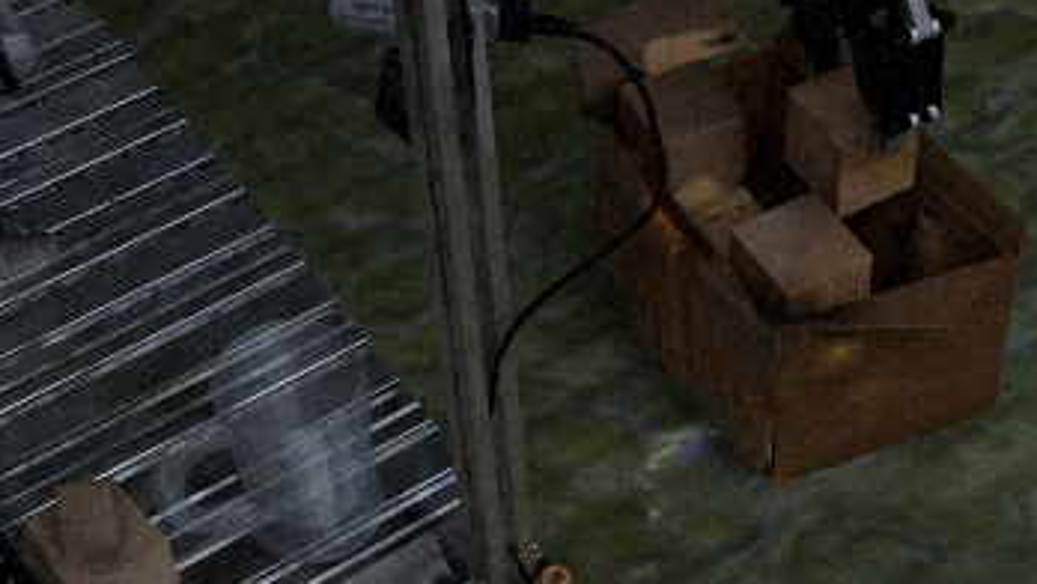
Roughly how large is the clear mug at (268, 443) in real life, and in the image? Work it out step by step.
Real span ≈ 14.1 cm
Opposite edges: (268, 322), (268, 554)
Span in the image = 554 − 322 = 232 px
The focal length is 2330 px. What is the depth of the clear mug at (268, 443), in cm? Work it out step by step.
Distance = focal length × real span / span in the image = 2330 × 14.1 / 232 = 141.6 cm
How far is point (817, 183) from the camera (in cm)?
134.9
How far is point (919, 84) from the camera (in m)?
1.245
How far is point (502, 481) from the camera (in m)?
1.296
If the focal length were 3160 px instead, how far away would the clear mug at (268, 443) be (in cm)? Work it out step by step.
Distance = focal length × real span / span in the image = 3160 × 14.1 / 232 = 192.1 cm
